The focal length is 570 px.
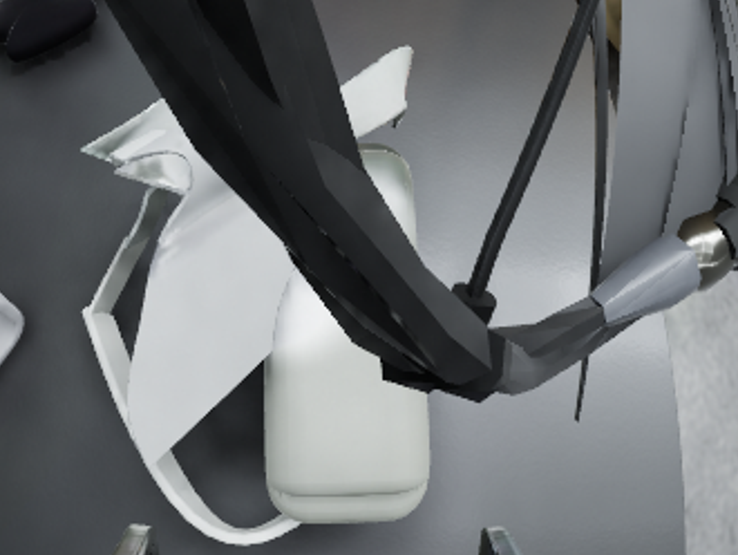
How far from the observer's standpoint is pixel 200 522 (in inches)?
8.48

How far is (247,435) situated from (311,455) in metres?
0.09

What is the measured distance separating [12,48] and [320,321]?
32.1 cm

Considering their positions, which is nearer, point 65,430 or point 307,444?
point 307,444

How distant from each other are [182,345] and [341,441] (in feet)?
0.24

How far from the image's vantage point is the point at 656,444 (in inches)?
11.60

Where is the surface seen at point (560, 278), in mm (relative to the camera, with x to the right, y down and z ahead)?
(114, 0, 325)

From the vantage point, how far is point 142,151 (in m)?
0.20

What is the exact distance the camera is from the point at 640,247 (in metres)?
0.09

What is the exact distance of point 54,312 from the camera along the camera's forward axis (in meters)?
0.29

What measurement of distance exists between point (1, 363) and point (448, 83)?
336mm

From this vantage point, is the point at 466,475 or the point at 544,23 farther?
the point at 544,23

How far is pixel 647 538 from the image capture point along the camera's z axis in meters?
0.28

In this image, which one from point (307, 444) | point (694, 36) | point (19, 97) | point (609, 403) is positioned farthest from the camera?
point (19, 97)

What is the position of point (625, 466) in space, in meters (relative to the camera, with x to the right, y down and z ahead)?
(0.148, 0.106, 0.289)

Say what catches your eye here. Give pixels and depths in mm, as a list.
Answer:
- headset (231, 258): 219 mm

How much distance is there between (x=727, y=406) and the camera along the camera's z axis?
1.18 m

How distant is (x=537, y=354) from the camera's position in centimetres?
7.2
